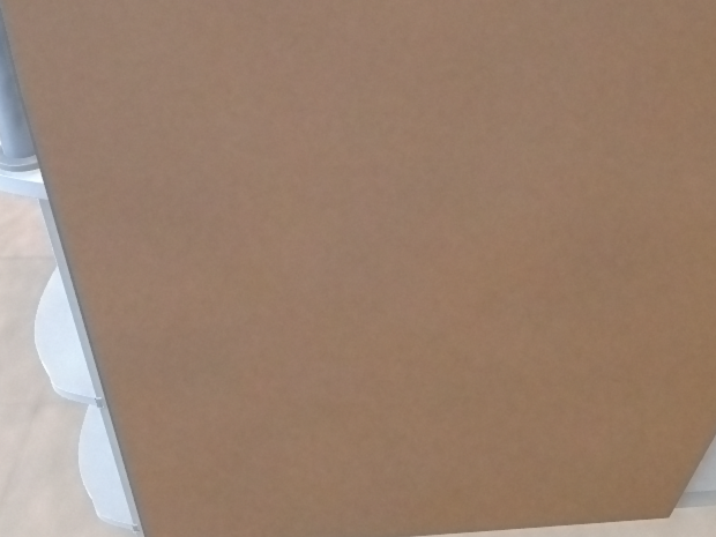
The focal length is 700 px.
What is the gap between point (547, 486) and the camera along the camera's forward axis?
0.788 meters

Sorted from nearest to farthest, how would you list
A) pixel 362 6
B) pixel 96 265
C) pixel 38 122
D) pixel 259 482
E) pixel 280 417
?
pixel 362 6
pixel 38 122
pixel 96 265
pixel 280 417
pixel 259 482

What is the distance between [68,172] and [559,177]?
1.138 ft

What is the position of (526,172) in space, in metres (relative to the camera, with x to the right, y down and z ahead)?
(0.125, -0.071, 0.509)

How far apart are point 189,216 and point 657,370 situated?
1.514 ft

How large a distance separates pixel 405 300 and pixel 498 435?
0.223 metres

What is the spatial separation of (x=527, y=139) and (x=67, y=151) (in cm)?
31.3

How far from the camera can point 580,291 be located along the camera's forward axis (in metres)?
0.592

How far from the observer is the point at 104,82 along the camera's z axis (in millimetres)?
447

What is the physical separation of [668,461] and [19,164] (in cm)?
70.6

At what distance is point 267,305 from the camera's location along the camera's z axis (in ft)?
1.902

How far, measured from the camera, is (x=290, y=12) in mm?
423

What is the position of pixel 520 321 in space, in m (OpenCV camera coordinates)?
(0.144, 0.047, 0.611)

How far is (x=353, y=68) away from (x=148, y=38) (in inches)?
4.96

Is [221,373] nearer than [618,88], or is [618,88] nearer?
[618,88]

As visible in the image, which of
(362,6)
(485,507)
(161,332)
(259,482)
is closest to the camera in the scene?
(362,6)

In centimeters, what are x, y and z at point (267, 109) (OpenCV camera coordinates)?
(-5.9, -10.6, 46.5)

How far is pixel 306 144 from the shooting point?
48.4cm

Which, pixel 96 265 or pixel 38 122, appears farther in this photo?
pixel 96 265

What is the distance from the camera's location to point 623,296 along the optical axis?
599mm

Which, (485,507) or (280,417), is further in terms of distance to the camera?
(485,507)

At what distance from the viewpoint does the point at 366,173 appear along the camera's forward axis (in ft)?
1.646

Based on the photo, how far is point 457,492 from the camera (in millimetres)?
781
